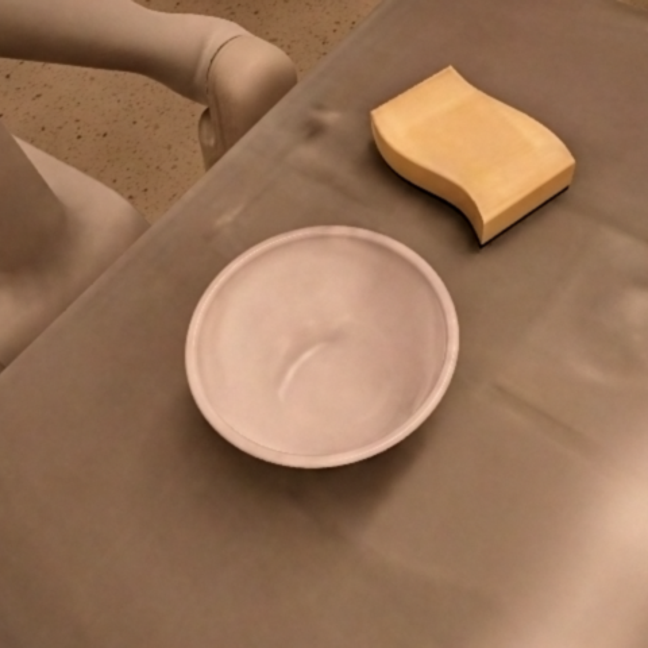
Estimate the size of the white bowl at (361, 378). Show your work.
Actual span ≈ 12.9 cm
Edges: (184, 346), (459, 346)
Span in pixels = 459 - 184 = 275 px
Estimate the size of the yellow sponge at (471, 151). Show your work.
Actual span ≈ 11.7 cm
Edges: (403, 92), (537, 209)
Span in pixels = √((537 - 403)² + (209 - 92)²) = 178 px
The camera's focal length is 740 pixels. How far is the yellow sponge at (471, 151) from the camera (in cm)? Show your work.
Distance from the camera = focal length × actual span / span in pixels = 740 × 11.7 / 178 = 48.6 cm
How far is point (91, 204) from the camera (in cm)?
128.4
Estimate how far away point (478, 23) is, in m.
0.547
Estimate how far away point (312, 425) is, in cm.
38.9
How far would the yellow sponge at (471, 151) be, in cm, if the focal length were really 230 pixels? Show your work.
Distance from the camera = focal length × actual span / span in pixels = 230 × 11.7 / 178 = 15.1 cm
